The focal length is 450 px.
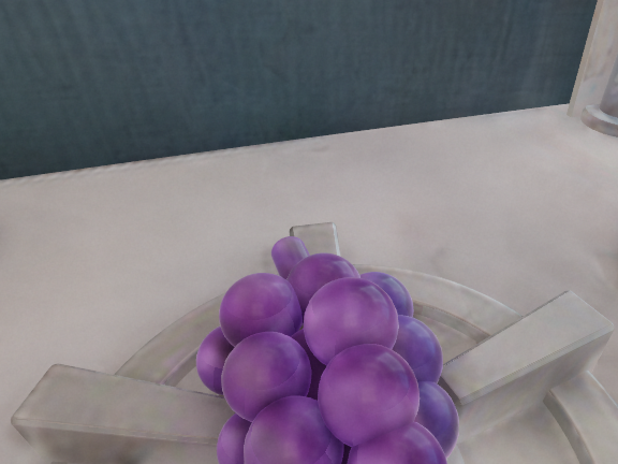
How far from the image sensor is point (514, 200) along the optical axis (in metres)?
0.181

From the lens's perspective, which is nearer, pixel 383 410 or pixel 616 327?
pixel 383 410

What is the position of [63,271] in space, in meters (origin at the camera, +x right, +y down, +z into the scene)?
(-0.084, 0.014, 0.164)

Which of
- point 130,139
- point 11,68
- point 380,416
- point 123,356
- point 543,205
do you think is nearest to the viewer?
point 380,416

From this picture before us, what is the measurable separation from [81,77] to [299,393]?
0.693 feet

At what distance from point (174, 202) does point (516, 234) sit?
0.138 m

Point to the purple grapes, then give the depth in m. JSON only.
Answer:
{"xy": [288, 381], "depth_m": 0.076}

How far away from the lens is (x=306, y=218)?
18.0 cm

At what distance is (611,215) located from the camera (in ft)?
0.553

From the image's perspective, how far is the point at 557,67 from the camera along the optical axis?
27.3 centimetres

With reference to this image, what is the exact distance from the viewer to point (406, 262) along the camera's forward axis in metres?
0.155

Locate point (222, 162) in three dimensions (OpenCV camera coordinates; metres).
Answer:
(-0.041, -0.033, 0.220)

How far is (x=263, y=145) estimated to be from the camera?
232 mm

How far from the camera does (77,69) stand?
226 millimetres

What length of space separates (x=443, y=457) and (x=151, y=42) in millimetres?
223

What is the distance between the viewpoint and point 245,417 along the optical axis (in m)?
0.077

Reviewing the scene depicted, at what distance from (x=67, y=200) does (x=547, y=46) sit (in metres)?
0.273

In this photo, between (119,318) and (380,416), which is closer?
(380,416)
